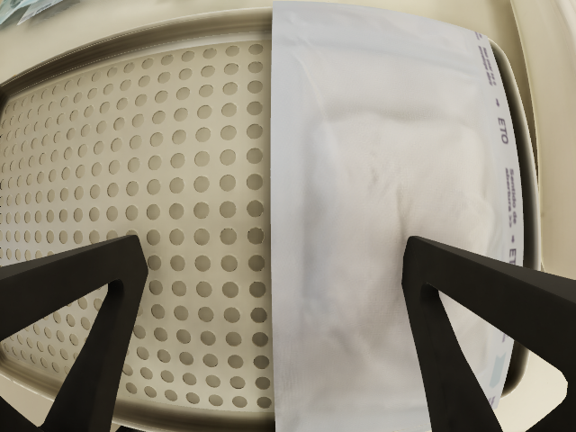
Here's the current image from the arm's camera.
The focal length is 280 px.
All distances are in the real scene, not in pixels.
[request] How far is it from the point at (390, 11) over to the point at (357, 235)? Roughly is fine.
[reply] 0.10 m
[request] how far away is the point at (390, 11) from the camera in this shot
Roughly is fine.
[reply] 0.09 m
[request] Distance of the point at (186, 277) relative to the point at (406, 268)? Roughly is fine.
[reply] 0.08 m
